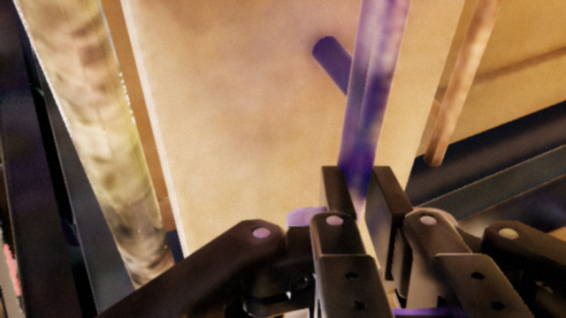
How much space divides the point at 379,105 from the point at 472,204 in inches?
10.14

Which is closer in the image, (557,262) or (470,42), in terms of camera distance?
(557,262)

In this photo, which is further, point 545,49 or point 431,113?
point 545,49

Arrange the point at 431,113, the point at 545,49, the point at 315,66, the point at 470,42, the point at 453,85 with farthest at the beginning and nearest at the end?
the point at 545,49 > the point at 431,113 > the point at 453,85 > the point at 470,42 > the point at 315,66

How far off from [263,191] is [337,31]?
0.233ft

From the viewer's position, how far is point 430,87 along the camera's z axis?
19.8 centimetres

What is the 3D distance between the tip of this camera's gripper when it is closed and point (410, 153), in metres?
0.067

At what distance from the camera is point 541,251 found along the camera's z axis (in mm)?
113

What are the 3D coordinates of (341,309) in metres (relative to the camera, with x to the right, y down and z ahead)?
(0.010, 0.026, 0.087)

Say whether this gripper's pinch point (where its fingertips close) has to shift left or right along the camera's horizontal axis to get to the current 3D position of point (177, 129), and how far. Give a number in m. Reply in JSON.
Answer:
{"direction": "left", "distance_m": 0.056}

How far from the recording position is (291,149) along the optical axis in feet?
0.611

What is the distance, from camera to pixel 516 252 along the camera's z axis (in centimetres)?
11.5

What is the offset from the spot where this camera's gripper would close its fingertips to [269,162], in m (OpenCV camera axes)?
(-0.029, -0.010, 0.014)

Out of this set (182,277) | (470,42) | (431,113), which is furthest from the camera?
(431,113)

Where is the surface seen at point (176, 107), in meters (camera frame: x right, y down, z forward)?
(-0.032, -0.015, 0.148)

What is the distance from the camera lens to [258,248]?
11.3 centimetres

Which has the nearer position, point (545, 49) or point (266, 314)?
point (266, 314)

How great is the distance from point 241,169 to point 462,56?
15.3cm

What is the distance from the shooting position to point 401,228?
0.436 ft

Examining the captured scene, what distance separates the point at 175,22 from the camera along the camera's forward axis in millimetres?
128

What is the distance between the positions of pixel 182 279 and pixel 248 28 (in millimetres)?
73

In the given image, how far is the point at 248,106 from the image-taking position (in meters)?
0.161

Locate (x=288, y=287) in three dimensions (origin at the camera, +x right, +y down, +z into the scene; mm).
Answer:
(1, 31, 122)

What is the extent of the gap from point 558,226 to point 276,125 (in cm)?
27.3

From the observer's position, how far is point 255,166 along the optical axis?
7.22 inches

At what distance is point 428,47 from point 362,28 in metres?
0.067

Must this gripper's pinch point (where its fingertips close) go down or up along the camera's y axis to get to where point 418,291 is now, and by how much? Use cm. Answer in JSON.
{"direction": "down", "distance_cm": 1.9}
